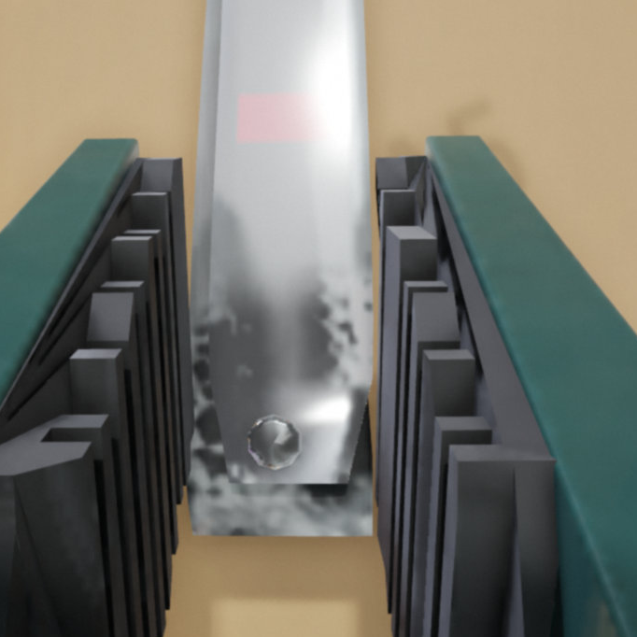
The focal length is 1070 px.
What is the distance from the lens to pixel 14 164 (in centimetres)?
11.6

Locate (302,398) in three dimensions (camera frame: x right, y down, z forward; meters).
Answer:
(-0.001, 0.006, 0.084)

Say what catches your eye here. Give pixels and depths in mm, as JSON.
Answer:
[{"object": "silver nail clippers", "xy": [254, 366], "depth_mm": 85}]

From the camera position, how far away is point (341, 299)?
8.4 centimetres

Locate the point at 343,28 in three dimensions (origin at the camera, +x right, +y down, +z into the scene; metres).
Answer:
(0.002, -0.024, 0.086)

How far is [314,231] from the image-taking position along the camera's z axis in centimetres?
8.4

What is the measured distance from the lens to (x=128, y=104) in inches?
4.64

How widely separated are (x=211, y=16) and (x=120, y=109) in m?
0.029

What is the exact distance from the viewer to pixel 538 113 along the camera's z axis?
0.119m

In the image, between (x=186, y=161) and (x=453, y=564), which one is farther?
(x=186, y=161)

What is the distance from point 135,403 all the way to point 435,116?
0.242ft

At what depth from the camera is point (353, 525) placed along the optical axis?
86 mm

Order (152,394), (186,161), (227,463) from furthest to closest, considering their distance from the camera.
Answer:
(186,161), (227,463), (152,394)

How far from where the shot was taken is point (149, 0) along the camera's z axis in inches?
4.72

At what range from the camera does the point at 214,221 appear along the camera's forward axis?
0.086 m

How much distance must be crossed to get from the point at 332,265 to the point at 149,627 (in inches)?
1.37
